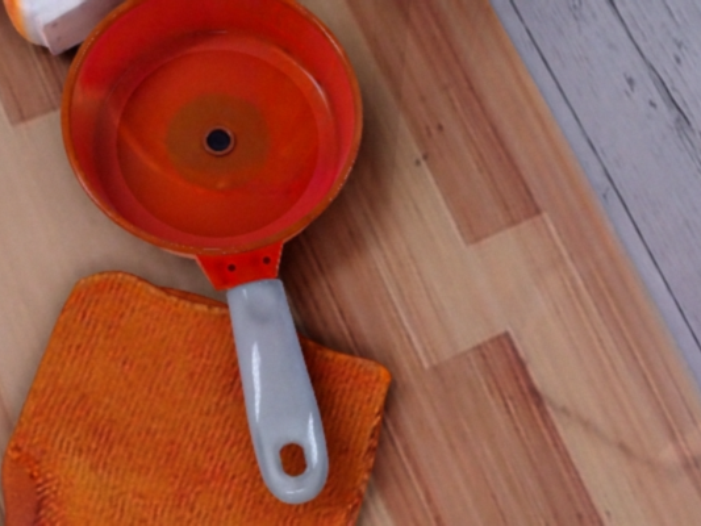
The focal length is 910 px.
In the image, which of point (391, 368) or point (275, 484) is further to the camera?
point (391, 368)

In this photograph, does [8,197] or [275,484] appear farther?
[8,197]

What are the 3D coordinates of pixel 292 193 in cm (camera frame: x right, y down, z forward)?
(-1.9, -2.3, 30.0)

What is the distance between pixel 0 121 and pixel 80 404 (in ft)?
0.323

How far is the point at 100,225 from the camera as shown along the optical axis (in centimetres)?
29.6

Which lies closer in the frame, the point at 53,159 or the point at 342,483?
the point at 342,483

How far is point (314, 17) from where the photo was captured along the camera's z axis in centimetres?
28.7

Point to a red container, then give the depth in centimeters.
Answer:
(255,104), 30.6 centimeters

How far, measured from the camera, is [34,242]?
293mm

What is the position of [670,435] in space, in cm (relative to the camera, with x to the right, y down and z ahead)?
(10.4, 5.7, 29.6)

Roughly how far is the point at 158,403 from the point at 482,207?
124 millimetres

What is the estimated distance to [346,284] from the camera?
299 millimetres

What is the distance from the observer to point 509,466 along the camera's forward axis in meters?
0.289

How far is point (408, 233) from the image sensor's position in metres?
0.305

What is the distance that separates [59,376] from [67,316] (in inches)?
0.73

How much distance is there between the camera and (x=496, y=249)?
0.306 meters

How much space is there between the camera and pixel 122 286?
0.936ft

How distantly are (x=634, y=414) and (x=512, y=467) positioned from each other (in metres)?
0.045
